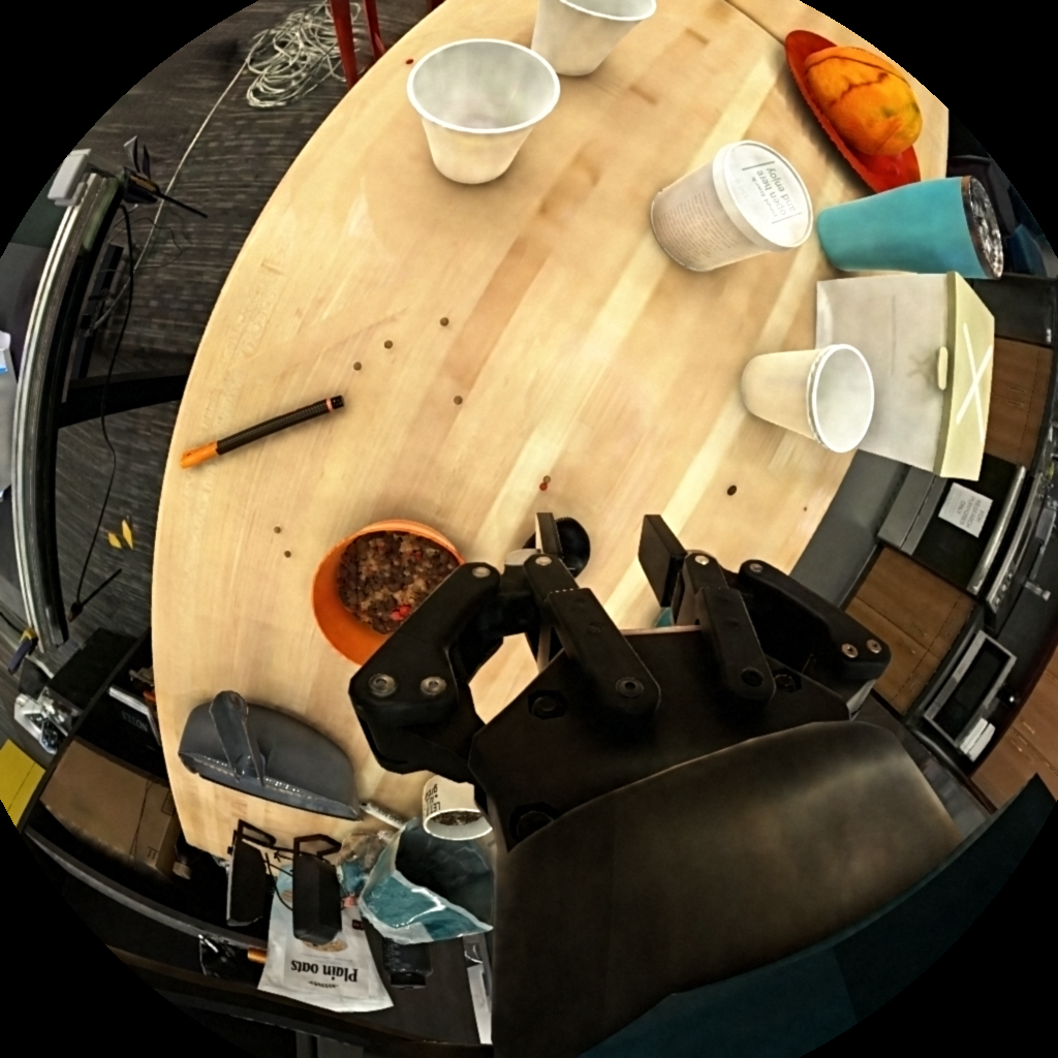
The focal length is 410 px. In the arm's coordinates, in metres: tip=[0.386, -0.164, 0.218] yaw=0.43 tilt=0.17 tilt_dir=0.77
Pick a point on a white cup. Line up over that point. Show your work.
White cup: pixel (479, 82)
Spot straight below the gripper: (531, 461)
Offset right in the picture ≈ -0.047 m
Offset up in the picture ≈ 0.266 m
Picture right, in the arm's axes = (cos(yaw), sin(yaw)) = (cos(0.43), sin(0.43)) = (0.909, 0.417)
Picture up, in the arm's axes = (-sin(yaw), cos(yaw)) = (-0.417, 0.909)
Move = offset right × picture right + offset up × picture up = -0.047 × (0.909, 0.417) + 0.266 × (-0.417, 0.909) = (-0.154, 0.222) m
Goal = tip + move = (0.386, -0.164) + (-0.154, 0.222) = (0.232, 0.058) m
Length of the move = √((-0.154)² + 0.222²) = 0.270 m
Lined up to begin with (within 0.02 m)? 0.270 ≥ 0.02, so no
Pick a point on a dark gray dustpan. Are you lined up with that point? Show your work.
Dark gray dustpan: pixel (272, 741)
Spot straight below the gripper: (531, 461)
Offset right in the picture ≈ -0.254 m
Offset up in the picture ≈ -0.237 m
Picture right, in the arm's axes = (cos(yaw), sin(yaw)) = (cos(0.43), sin(0.43)) = (0.909, 0.417)
Picture up, in the arm's axes = (-sin(yaw), cos(yaw)) = (-0.417, 0.909)
Move = offset right × picture right + offset up × picture up = -0.254 × (0.909, 0.417) + (-0.237) × (-0.417, 0.909) = (-0.132, -0.321) m
Goal = tip + move = (0.386, -0.164) + (-0.132, -0.321) = (0.254, -0.485) m
Length of the move = √((-0.132)² + (-0.321)²) = 0.347 m
Lined up (within 0.02 m)? 0.347 ≥ 0.02, so no
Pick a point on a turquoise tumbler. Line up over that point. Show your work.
Turquoise tumbler: pixel (851, 234)
Spot straight below the gripper: (531, 461)
Offset right in the picture ≈ 0.281 m
Offset up in the picture ≈ 0.234 m
Picture right, in the arm's axes = (cos(yaw), sin(yaw)) = (cos(0.43), sin(0.43)) = (0.909, 0.417)
Picture up, in the arm's axes = (-sin(yaw), cos(yaw)) = (-0.417, 0.909)
Move = offset right × picture right + offset up × picture up = 0.281 × (0.909, 0.417) + 0.234 × (-0.417, 0.909) = (0.158, 0.330) m
Goal = tip + move = (0.386, -0.164) + (0.158, 0.330) = (0.544, 0.166) m
Length of the move = √(0.158² + 0.330²) = 0.366 m
Lined up to begin with (within 0.02 m)? 0.366 ≥ 0.02, so no
